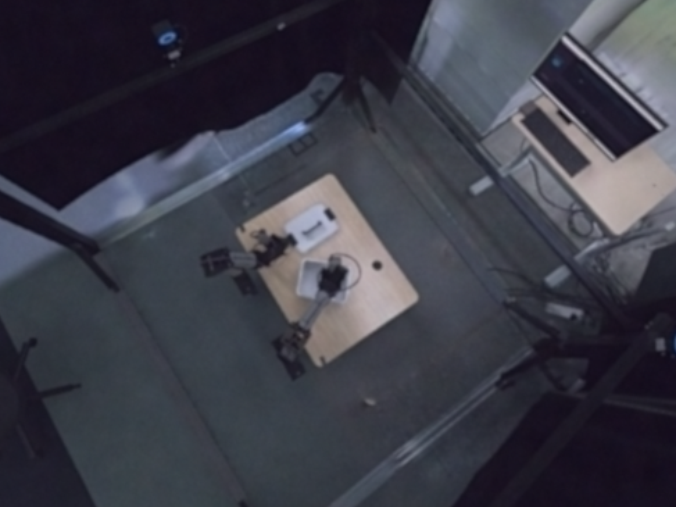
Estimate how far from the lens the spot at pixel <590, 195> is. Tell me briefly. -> The depth of the spot at pixel <590, 195> is 2.34 m.
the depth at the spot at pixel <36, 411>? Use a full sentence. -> The spot at pixel <36, 411> appears at a camera distance of 2.62 m.
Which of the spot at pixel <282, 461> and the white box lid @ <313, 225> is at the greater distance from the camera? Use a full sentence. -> Of the spot at pixel <282, 461> and the white box lid @ <313, 225>, the more remote from the camera is the spot at pixel <282, 461>.
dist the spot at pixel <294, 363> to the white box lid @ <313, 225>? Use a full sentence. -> The distance from the spot at pixel <294, 363> to the white box lid @ <313, 225> is 0.67 m.
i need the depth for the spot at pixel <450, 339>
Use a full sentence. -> The distance between the lens and the spot at pixel <450, 339> is 2.86 m.
